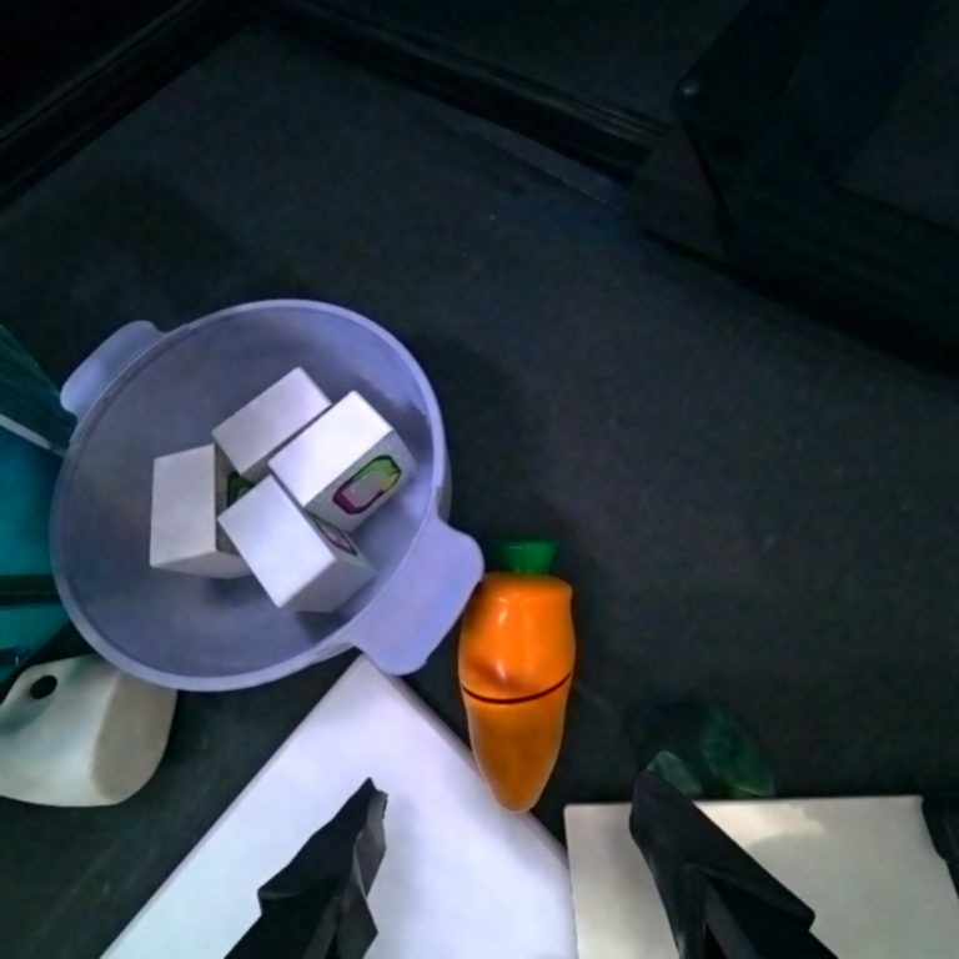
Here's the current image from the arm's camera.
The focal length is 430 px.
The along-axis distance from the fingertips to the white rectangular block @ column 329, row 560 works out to 0.028m.
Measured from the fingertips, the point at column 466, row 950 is 0.065m away.
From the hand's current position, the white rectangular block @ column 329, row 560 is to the left.
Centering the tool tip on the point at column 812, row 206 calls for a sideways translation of 0.112m to the right.
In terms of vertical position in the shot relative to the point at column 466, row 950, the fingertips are further up.
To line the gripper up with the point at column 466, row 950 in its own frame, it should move 0.011m to the left and 0.063m down.
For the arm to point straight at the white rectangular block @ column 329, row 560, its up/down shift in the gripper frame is 0.049m up.
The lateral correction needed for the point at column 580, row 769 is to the right.
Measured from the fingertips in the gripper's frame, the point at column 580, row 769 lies 0.025m to the right, 0.024m down and 0.034m forward.
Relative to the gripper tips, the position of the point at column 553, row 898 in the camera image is lower.
